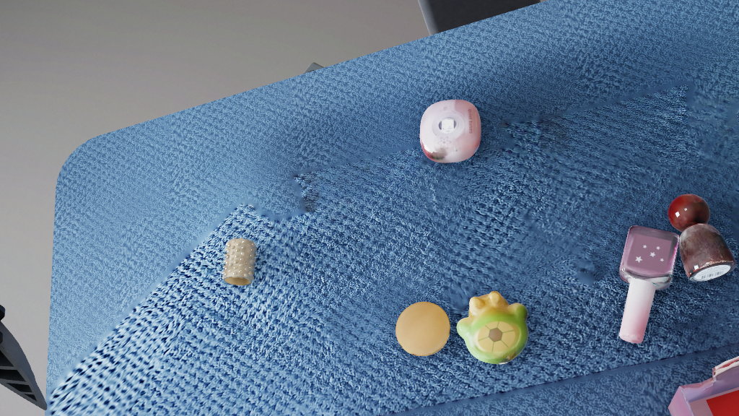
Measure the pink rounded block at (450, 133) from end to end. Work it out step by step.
Physical size ≈ 5.3 cm
Opposite edges: (450, 99), (450, 162)
Size in pixels = 162 − 99 = 63 px
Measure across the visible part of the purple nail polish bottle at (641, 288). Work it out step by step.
Physical size ≈ 8.1 cm
Opposite edges: (630, 342), (655, 229)
Size in pixels = √((655 − 630)² + (342 − 229)²) = 116 px
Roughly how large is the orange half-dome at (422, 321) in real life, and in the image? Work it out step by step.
Physical size ≈ 4.0 cm
Opposite edges: (422, 301), (422, 356)
Size in pixels = 356 − 301 = 55 px
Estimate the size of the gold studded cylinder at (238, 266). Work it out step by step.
Physical size ≈ 4.0 cm
Opposite edges: (237, 285), (242, 238)
Size in pixels = √((242 − 237)² + (285 − 238)²) = 47 px
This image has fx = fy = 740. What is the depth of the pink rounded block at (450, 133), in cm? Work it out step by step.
Depth = focal length × physical size ÷ size in pixels = 740 × 5.3 ÷ 63 = 62.3 cm
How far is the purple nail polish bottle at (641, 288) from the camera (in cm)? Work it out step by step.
Depth = focal length × physical size ÷ size in pixels = 740 × 8.1 ÷ 116 = 51.7 cm
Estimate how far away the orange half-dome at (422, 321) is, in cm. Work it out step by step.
Depth = focal length × physical size ÷ size in pixels = 740 × 4.0 ÷ 55 = 53.8 cm
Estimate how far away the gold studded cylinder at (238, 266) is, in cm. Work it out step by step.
Depth = focal length × physical size ÷ size in pixels = 740 × 4.0 ÷ 47 = 63.0 cm
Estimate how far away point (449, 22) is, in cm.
76.7
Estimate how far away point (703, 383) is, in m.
0.442
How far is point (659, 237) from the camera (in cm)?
51.0
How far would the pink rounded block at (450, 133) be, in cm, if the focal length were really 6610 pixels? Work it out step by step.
Depth = focal length × physical size ÷ size in pixels = 6610 × 5.3 ÷ 63 = 556.1 cm
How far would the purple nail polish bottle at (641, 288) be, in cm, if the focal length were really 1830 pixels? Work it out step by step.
Depth = focal length × physical size ÷ size in pixels = 1830 × 8.1 ÷ 116 = 127.8 cm
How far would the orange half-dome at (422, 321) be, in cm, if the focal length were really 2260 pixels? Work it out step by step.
Depth = focal length × physical size ÷ size in pixels = 2260 × 4.0 ÷ 55 = 164.4 cm
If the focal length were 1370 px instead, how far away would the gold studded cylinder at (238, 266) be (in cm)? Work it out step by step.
Depth = focal length × physical size ÷ size in pixels = 1370 × 4.0 ÷ 47 = 116.6 cm
